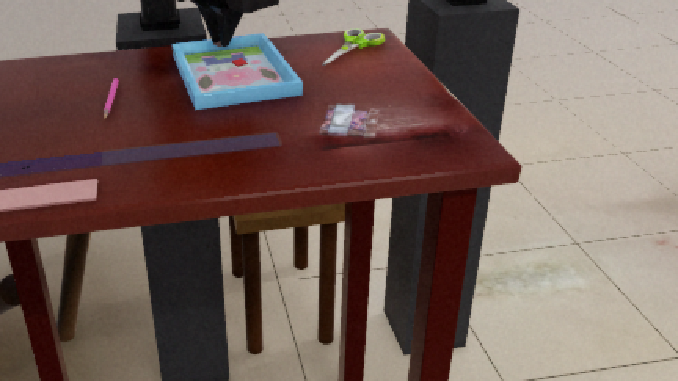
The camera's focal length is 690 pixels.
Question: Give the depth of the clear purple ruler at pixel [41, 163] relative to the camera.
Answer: around 69.8 cm

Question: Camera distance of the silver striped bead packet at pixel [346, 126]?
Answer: around 78.4 cm

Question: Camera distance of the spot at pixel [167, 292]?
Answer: around 129.3 cm

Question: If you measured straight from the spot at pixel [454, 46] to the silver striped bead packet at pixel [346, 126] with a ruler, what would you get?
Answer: around 45.8 cm

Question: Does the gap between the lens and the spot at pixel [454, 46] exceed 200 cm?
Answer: nope

